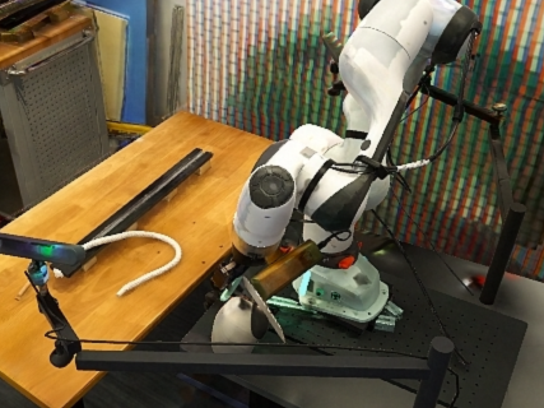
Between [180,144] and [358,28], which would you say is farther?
[180,144]

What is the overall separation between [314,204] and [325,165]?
6.6 cm

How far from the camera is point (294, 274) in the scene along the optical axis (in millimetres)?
1106

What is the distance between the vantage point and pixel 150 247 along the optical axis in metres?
1.75

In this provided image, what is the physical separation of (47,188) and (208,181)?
971 mm

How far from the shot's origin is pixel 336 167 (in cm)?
104.0

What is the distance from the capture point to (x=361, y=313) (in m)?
1.48

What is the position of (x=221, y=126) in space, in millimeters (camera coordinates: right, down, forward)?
(-183, -277, 2297)

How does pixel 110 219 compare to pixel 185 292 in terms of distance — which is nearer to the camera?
pixel 185 292

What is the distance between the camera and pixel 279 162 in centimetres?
100.7

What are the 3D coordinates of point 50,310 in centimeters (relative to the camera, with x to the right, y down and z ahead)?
(-37.2, 18.0, 104.3)

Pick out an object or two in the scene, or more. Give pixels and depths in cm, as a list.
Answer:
- rounded white headgear [236, 321]: 130.9 cm
- long black beam [115, 223]: 175.5 cm

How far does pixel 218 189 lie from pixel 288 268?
0.92 meters

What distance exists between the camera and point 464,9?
1.17 metres

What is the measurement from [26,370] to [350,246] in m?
0.79

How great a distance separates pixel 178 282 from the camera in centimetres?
165.3

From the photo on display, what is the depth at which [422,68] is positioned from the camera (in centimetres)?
128.5

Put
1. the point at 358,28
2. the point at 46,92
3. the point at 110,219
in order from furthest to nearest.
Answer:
1. the point at 46,92
2. the point at 110,219
3. the point at 358,28
